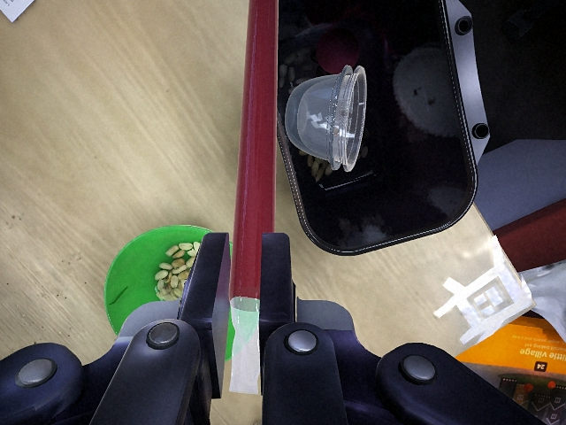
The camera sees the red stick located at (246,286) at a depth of 9.9 centimetres.
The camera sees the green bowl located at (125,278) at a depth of 41.2 centimetres.
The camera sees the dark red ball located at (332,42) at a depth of 36.3 centimetres.
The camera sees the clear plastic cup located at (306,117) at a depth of 34.6 centimetres.
